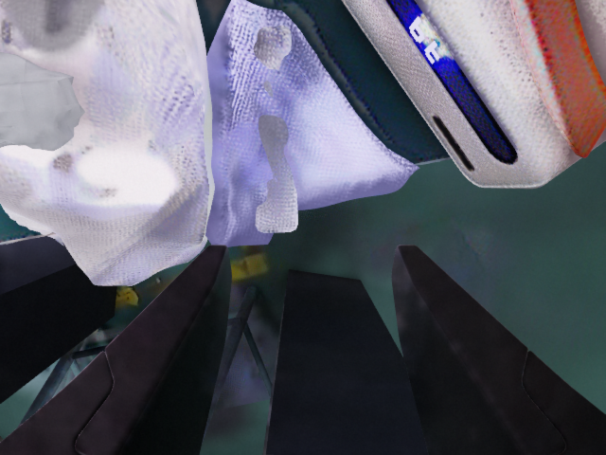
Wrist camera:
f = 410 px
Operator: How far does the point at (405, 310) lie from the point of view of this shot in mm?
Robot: 83 millimeters
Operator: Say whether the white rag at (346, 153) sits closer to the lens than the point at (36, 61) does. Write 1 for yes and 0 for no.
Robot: 0
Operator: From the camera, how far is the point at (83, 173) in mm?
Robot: 186 millimeters
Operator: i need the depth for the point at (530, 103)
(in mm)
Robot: 170 millimeters
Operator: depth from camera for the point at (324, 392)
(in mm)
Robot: 363 millimeters
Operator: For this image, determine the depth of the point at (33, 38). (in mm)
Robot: 155 millimeters
